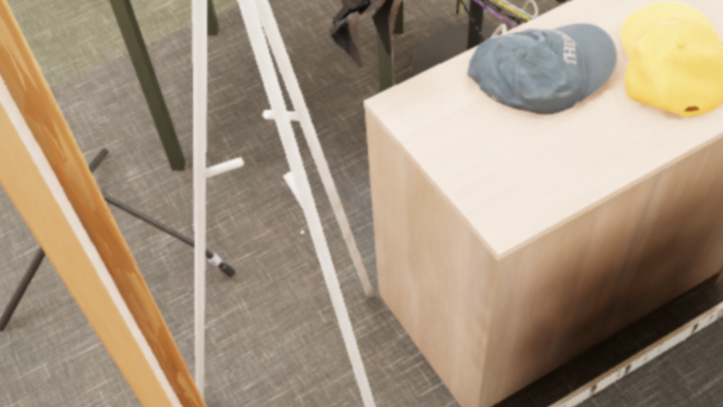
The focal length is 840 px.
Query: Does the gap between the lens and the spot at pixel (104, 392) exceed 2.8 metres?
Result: No.
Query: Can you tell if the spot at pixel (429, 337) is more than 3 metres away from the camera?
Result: No.
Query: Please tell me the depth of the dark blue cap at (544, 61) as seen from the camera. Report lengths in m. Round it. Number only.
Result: 1.5
